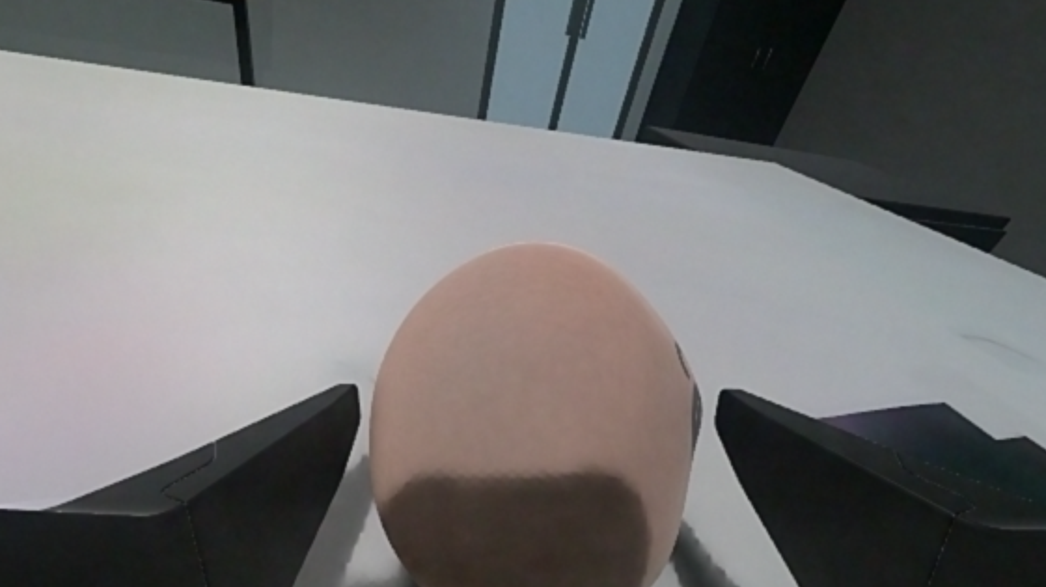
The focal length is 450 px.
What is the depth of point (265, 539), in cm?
7.2
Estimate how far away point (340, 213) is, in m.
0.287
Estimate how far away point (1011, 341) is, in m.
0.320
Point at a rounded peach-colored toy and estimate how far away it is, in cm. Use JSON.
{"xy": [564, 451], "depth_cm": 7.4}
